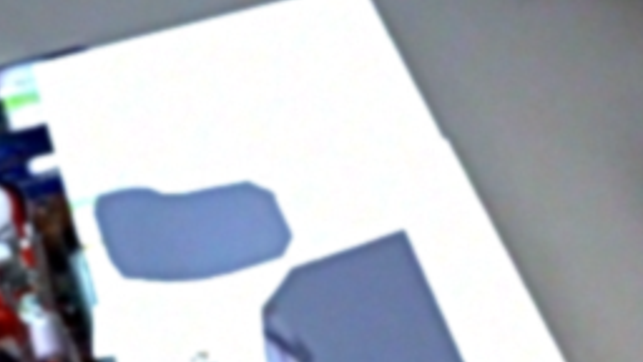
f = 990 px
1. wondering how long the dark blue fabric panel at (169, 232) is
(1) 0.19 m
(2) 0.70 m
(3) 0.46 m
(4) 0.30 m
(3)
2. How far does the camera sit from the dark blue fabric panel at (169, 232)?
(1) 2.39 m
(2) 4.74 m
(1)
